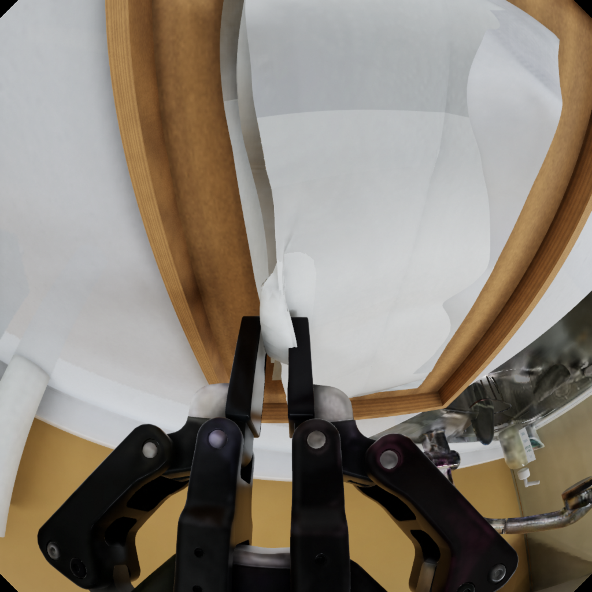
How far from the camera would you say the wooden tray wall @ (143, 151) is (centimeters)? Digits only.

7.2

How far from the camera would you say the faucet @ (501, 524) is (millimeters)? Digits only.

253

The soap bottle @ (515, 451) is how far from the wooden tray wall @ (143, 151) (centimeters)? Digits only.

93.9

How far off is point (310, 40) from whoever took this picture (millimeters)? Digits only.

41

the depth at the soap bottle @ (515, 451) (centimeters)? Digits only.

52.7

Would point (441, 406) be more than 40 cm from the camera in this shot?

No

